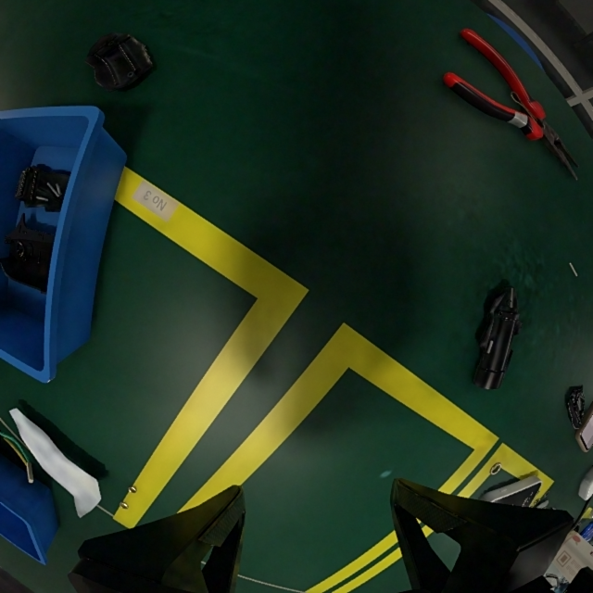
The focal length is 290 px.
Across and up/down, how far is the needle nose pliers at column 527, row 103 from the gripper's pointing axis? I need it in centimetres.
Right: 18.4 centimetres and up: 25.0 centimetres.

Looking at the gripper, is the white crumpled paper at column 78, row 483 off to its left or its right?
Left.

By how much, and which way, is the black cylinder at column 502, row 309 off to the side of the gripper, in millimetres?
Right: 131 millimetres.

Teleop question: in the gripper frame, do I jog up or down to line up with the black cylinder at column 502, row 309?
Up.

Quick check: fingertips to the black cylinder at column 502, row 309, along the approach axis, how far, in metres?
0.061 metres.

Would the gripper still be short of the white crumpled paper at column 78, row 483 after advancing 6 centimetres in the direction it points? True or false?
False.

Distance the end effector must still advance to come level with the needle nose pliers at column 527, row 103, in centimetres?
4.4 centimetres.

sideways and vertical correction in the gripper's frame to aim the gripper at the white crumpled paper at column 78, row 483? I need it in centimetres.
Left: 17.8 centimetres and down: 5.6 centimetres.

